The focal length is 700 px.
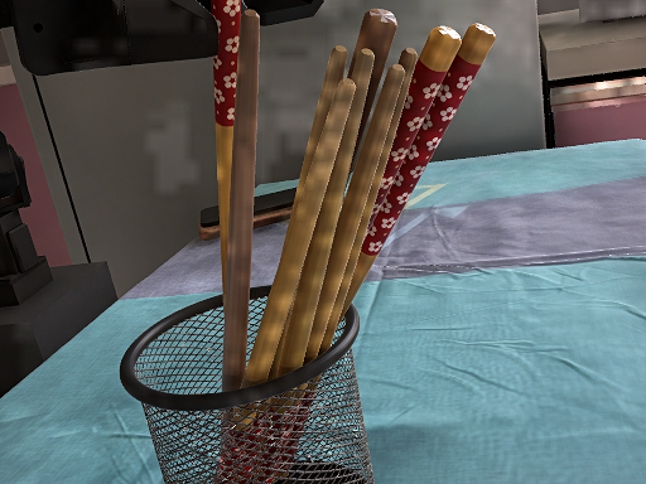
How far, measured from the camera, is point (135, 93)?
1.120 m

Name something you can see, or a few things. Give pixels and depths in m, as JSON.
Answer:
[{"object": "plain brown chopstick", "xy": [245, 59], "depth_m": 0.146}, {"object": "black mesh cup", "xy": [144, 393], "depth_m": 0.240}, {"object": "wooden chopstick", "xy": [292, 248], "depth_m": 0.187}]

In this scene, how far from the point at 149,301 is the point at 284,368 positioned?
1.252 feet

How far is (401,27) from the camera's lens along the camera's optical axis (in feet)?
3.228

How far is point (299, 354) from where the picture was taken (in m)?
0.233

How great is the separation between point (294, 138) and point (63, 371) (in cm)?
65.0

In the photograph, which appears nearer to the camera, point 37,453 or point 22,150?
point 37,453

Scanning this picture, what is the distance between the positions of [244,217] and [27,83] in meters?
1.116

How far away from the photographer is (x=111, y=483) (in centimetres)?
36.3

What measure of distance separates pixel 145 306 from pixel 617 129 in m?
0.716

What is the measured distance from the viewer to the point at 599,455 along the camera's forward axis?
316 mm

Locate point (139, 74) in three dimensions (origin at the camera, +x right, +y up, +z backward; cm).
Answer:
(-28.9, 26.3, -110.7)

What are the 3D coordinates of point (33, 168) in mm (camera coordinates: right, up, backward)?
(-650, 166, -1580)

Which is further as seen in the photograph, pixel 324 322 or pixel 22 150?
pixel 22 150

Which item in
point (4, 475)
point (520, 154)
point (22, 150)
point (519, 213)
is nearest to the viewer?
point (4, 475)

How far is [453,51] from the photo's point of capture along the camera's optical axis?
0.179m

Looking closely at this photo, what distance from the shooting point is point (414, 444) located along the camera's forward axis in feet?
1.138

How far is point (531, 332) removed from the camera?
43.0cm
